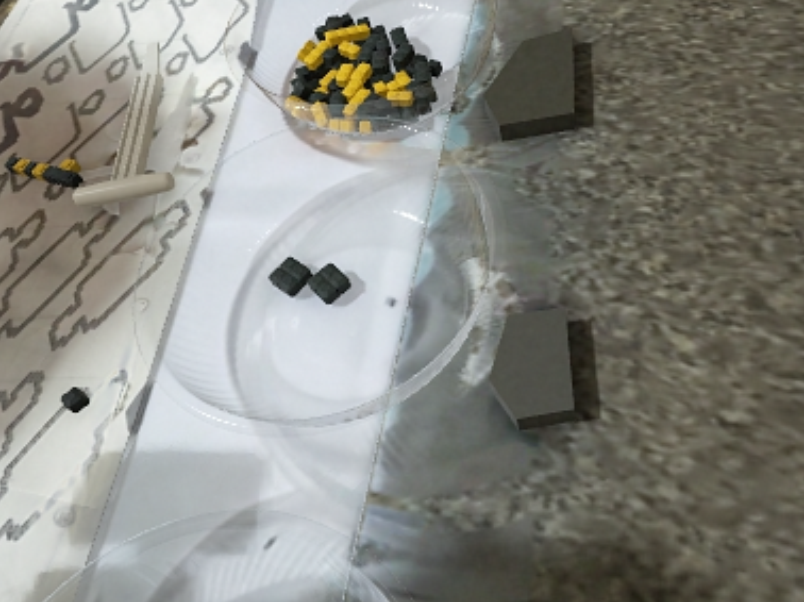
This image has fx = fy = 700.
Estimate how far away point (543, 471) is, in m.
0.291
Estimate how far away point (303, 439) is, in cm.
31.0
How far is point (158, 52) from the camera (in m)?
0.472
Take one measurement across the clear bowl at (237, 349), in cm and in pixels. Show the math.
True size ≈ 16.5 cm
Edge pixels: (145, 364), (495, 189)
Apparent size = √((495 − 145)² + (364 − 189)²) = 391 px
